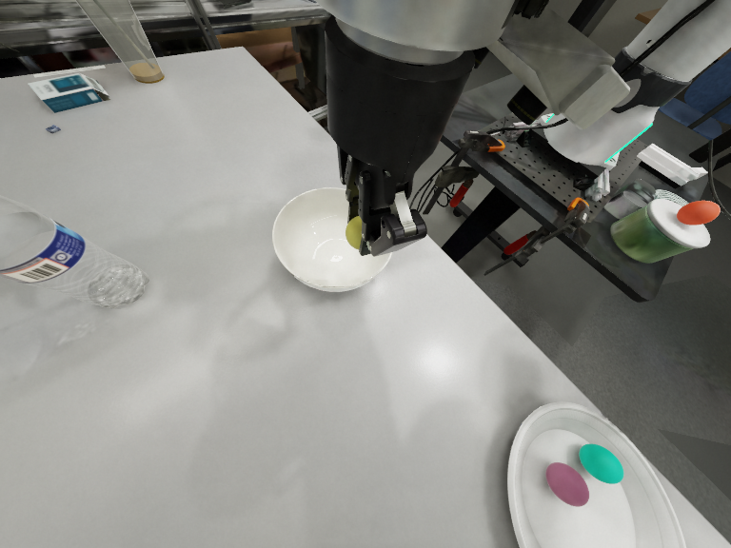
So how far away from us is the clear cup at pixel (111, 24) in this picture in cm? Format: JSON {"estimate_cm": 41.4}
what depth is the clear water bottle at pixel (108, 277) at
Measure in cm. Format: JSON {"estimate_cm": 26.0}
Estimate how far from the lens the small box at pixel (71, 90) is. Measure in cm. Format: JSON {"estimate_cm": 43.0}
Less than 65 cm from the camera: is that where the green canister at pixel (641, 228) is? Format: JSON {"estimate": true}
